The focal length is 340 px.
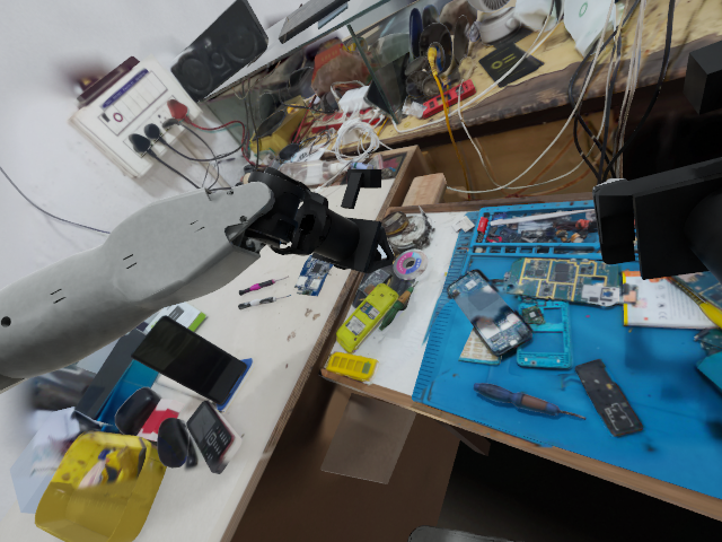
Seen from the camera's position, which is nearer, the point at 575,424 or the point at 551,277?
the point at 575,424

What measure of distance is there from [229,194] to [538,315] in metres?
0.368

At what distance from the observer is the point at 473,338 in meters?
0.440

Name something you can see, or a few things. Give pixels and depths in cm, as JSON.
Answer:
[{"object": "blue repair mat", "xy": [690, 435], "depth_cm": 30.2}, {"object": "yellow container", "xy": [104, 497], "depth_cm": 60.7}, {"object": "solder wick spool", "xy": [401, 270], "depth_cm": 56.0}, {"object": "black keypad phone", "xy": [217, 433], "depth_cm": 54.8}, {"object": "black smartphone", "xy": [213, 376], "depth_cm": 57.6}, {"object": "black mouse", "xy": [168, 433], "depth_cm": 56.6}]

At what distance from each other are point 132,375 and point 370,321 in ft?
1.865

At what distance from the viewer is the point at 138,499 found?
20.70 inches

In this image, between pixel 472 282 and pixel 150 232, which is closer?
pixel 150 232

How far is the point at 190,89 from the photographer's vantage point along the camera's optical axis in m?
0.942

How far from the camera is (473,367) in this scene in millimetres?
423

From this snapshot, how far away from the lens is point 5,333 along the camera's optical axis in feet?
1.038

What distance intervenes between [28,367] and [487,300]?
51.8 cm

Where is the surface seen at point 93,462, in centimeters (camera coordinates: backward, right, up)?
(-68.2, -54.5, -38.9)

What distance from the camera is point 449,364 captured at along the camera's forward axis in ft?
1.442

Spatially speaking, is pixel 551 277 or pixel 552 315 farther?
pixel 551 277

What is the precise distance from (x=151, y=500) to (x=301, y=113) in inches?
38.16

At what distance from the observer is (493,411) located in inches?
15.14

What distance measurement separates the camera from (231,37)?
86.4 centimetres

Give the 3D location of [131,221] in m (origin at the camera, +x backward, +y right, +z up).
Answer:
(-0.327, -0.223, 0.048)
